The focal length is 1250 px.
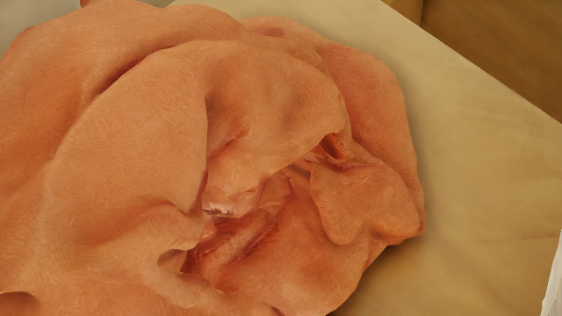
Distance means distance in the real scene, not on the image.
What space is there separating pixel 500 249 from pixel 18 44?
31.4 cm

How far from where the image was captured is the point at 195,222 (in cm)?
62.1

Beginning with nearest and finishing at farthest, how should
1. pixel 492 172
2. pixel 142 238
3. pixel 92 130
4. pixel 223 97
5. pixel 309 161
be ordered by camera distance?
pixel 142 238
pixel 92 130
pixel 223 97
pixel 309 161
pixel 492 172

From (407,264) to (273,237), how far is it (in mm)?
87

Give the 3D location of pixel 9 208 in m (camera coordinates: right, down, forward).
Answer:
(-0.137, 0.025, 0.627)

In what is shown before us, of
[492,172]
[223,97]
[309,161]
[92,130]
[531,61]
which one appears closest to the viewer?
[92,130]

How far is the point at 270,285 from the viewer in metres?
0.71

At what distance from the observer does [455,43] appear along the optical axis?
1.09 metres

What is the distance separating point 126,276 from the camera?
592 mm

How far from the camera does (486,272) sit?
752 mm

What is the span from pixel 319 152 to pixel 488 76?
5.90 inches

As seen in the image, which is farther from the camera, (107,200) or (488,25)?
(488,25)

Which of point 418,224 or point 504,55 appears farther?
point 504,55

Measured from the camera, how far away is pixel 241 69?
0.70 meters

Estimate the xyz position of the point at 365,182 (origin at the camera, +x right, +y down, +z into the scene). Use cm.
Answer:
(4.9, 1.4, 72.2)

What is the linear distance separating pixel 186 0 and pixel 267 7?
5.8cm

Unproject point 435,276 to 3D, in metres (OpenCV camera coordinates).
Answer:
(0.093, 0.072, 0.749)

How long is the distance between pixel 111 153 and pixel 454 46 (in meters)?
0.52

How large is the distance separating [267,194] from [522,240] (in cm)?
16.2

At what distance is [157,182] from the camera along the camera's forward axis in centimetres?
62.6

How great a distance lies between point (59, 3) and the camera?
0.89 metres

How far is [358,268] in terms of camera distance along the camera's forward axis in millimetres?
724

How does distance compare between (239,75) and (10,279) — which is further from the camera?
(239,75)
